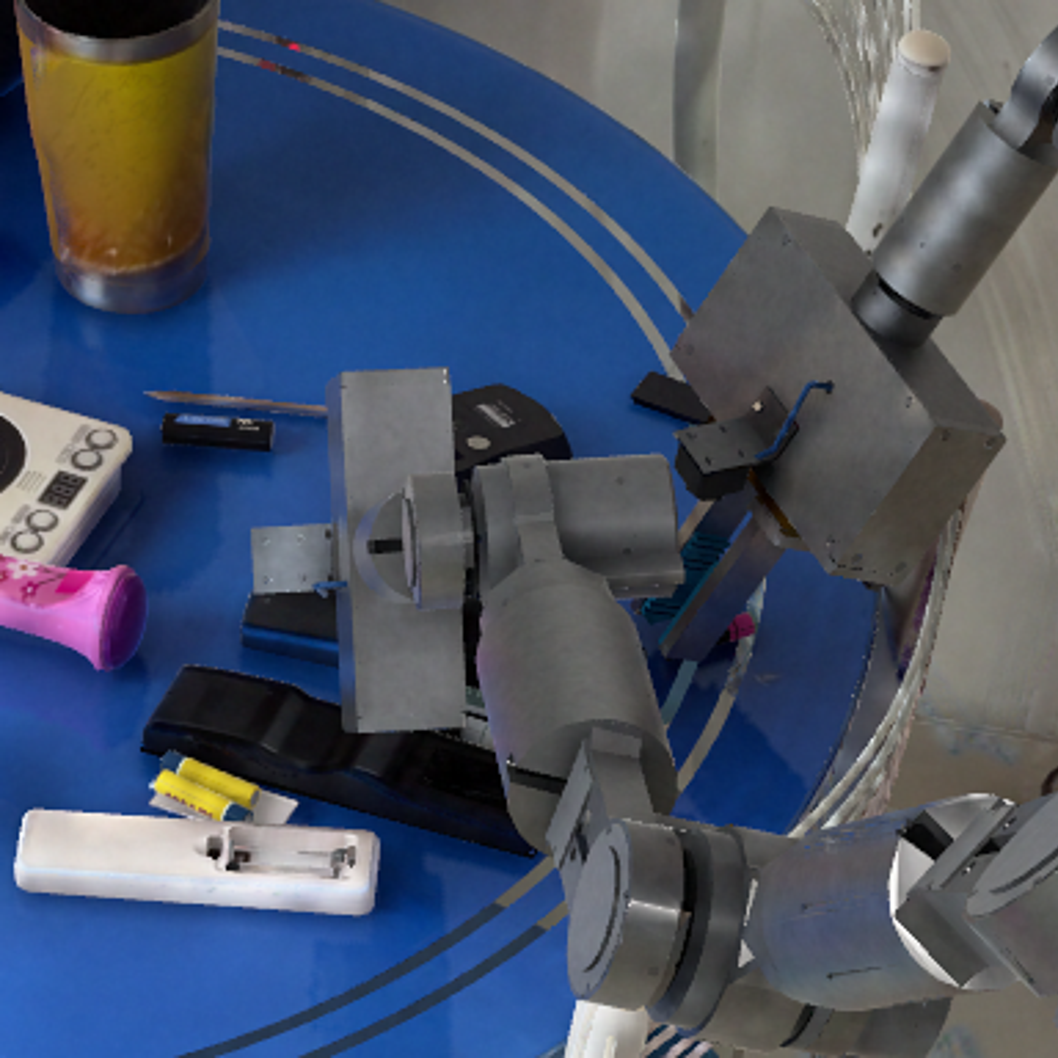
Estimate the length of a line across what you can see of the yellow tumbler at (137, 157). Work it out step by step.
Actual size: about 7.9 cm
Edges: (36, 157), (212, 157)
Size in the image = 212 - 36 = 176 px
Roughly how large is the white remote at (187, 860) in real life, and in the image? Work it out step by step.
Actual size: about 14.6 cm
Edges: (19, 848), (376, 874)
Size in the image = sqrt((376 - 19)^2 + (874 - 848)^2) = 358 px
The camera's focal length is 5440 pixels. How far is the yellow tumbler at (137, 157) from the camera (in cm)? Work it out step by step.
Depth = focal length * actual size / size in the image = 5440 * 7.9 / 176 = 244.2 cm
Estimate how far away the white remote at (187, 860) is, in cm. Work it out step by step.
Depth = focal length * actual size / size in the image = 5440 * 14.6 / 358 = 221.9 cm
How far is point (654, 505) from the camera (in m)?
2.01
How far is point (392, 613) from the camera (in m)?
2.16
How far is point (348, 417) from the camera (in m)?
2.16
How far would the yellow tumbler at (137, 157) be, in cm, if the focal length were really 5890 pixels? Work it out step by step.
Depth = focal length * actual size / size in the image = 5890 * 7.9 / 176 = 264.4 cm
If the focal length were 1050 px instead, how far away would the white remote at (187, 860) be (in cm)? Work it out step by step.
Depth = focal length * actual size / size in the image = 1050 * 14.6 / 358 = 42.8 cm
